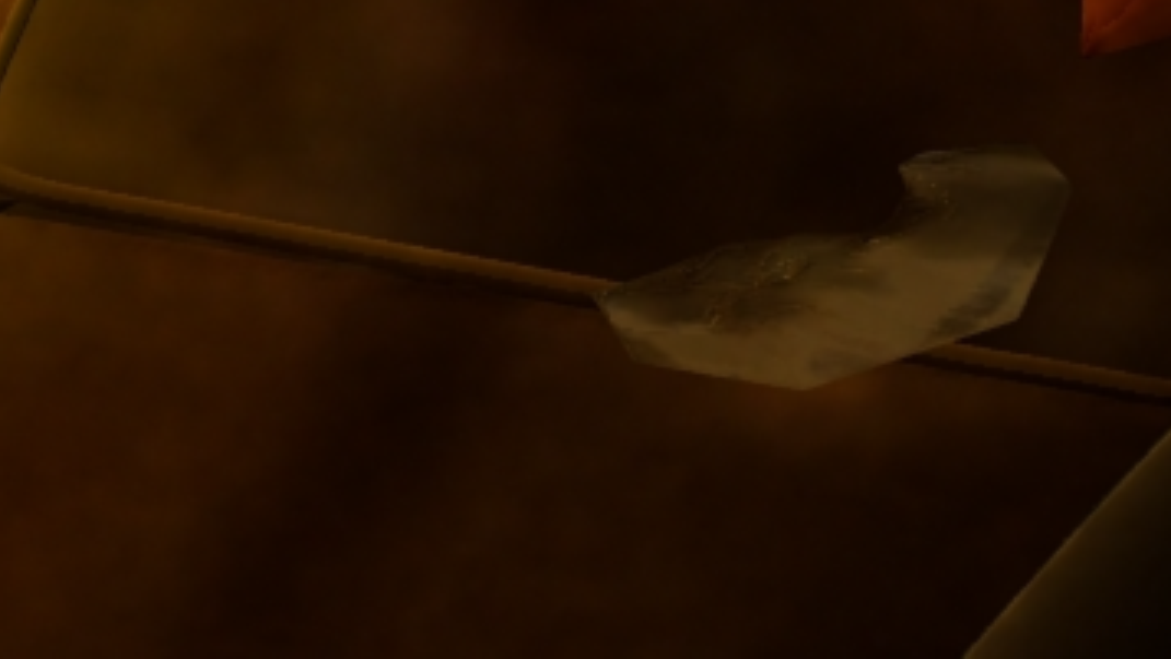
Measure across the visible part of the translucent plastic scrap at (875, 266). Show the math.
Physical size ≈ 9.4 cm
Edge pixels: (626, 350), (1065, 204)
Size in the image = sqrt((1065 - 626)^2 + (350 - 204)^2) = 463 px
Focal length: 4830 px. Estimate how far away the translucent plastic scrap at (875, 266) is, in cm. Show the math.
Distance = focal length * physical size / size in the image = 4830 * 9.4 / 463 = 98.1 cm
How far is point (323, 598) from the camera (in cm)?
93.6
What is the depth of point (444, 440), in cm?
96.1
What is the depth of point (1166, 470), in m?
0.78
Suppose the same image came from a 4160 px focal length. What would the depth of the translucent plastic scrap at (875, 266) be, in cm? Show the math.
Distance = focal length * physical size / size in the image = 4160 * 9.4 / 463 = 84.5 cm
